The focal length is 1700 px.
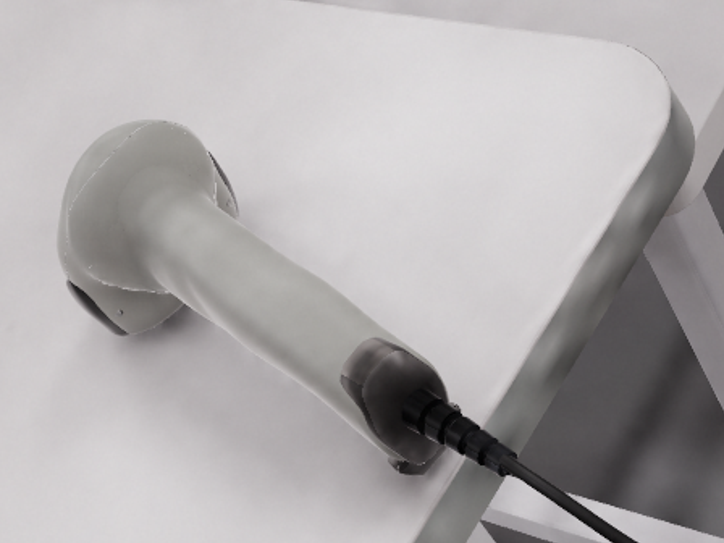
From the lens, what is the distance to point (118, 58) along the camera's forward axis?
0.718 metres

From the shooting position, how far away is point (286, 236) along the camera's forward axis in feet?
1.993

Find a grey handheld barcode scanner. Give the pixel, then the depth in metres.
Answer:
(178, 207), 0.538 metres

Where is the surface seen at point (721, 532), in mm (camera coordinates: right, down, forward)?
(272, 200, 1337)

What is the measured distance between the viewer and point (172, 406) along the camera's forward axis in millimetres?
580

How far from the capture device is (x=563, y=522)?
1295 millimetres

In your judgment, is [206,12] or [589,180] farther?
[206,12]

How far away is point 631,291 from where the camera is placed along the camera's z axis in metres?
1.517

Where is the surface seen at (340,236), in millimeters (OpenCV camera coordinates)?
(-8, -12, 596)

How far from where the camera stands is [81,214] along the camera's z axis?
0.536 metres

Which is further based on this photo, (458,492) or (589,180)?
(589,180)

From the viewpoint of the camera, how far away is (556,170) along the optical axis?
572 mm

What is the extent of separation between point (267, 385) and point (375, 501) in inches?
2.67

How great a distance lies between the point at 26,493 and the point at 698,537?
75.5 centimetres

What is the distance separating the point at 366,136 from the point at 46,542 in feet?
0.608

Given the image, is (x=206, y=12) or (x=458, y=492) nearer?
(x=458, y=492)

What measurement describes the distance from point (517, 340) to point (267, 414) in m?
0.086

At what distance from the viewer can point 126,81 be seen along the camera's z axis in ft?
2.315
